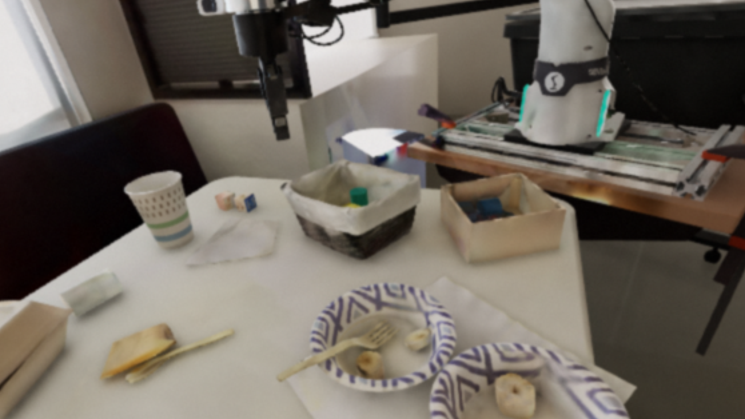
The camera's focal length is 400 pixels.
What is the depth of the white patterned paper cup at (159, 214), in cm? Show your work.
True span ~ 13.5 cm
Opposite edges: (150, 173), (167, 250)
Span in pixels = sqrt((167 - 150)**2 + (250 - 173)**2) = 79 px
Depth = focal length * true span / span in pixels = 400 * 13.5 / 79 = 68.4 cm
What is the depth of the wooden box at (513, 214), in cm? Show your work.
True span ~ 16.8 cm
Opposite edges: (444, 226), (563, 206)
Span in pixels = sqrt((563 - 444)**2 + (226 - 206)**2) = 121 px
Depth = focal length * true span / span in pixels = 400 * 16.8 / 121 = 55.5 cm
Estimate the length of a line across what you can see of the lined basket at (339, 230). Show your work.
True span ~ 20.6 cm
Opposite edges: (284, 195), (413, 222)
Span in pixels = sqrt((413 - 284)**2 + (222 - 195)**2) = 132 px
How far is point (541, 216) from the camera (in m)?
0.525
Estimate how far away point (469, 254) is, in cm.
54.0
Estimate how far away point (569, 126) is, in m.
0.712
